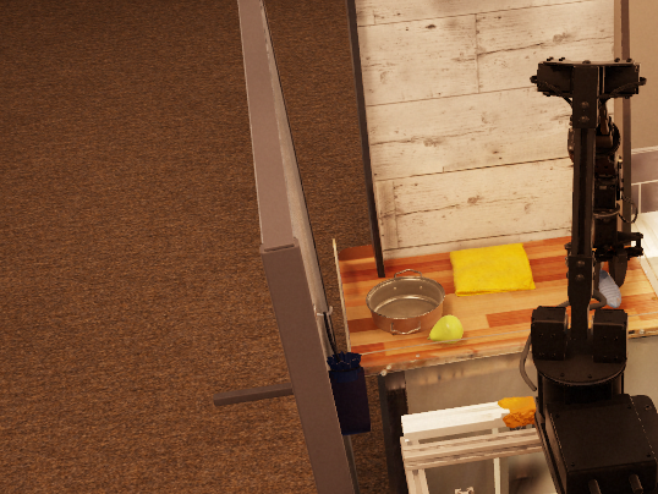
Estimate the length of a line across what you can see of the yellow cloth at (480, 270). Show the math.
True span: about 10.2 cm
Edge pixels: (452, 274), (529, 265)
Apparent span = sqrt((529 - 452)^2 + (274 - 265)^2) = 78 px
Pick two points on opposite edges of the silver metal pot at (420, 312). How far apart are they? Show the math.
True span: about 9.8 cm
Edge pixels: (371, 316), (443, 289)
Apparent span = sqrt((443 - 371)^2 + (316 - 289)^2) = 77 px
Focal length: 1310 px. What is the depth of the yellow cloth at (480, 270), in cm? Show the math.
Distance from the camera = focal length * true span / apparent span = 1310 * 10.2 / 78 = 171.3 cm
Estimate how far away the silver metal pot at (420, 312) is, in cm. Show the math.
Distance from the camera = focal length * true span / apparent span = 1310 * 9.8 / 77 = 166.7 cm
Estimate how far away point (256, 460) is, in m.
2.270
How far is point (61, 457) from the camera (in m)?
2.306
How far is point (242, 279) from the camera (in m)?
2.789
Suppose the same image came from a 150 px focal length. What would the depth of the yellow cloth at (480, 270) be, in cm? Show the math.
Distance from the camera = focal length * true span / apparent span = 150 * 10.2 / 78 = 19.6 cm
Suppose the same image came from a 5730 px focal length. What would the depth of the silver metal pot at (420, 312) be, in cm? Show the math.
Distance from the camera = focal length * true span / apparent span = 5730 * 9.8 / 77 = 729.3 cm
